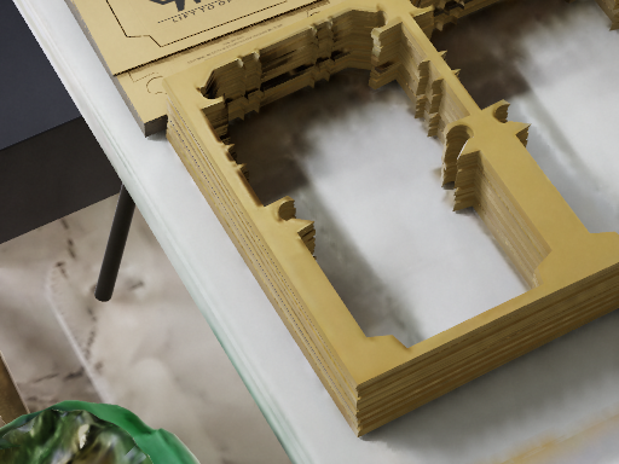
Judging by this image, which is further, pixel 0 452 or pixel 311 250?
pixel 0 452

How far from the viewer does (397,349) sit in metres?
1.96

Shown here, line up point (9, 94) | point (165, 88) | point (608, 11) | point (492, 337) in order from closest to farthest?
point (492, 337) → point (165, 88) → point (608, 11) → point (9, 94)

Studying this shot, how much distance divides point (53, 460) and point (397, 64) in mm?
585

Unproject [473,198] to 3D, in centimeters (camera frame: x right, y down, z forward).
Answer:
(16.7, -3.4, 215.5)

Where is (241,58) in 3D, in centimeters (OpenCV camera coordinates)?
(-6.9, -17.6, 214.6)

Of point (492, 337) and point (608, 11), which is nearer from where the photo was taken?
point (492, 337)

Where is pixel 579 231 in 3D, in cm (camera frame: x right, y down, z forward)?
(26.0, -0.1, 203.3)

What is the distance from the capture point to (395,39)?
7.204 feet

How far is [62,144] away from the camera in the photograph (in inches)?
112.85

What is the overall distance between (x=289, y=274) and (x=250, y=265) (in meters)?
0.12

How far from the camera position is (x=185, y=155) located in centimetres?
218.1

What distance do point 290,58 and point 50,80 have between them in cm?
75.6

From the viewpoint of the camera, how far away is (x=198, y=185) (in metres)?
2.17

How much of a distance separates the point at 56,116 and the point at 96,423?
24.52 inches

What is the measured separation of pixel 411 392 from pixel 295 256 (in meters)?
0.17

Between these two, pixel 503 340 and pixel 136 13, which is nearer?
pixel 503 340

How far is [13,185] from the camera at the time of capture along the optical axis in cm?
288.4

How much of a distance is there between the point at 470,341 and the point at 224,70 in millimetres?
393

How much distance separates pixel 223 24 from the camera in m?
2.26

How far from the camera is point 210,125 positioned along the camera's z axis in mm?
2100

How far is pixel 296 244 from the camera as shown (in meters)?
2.02

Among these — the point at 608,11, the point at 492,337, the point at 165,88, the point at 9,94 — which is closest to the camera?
the point at 492,337
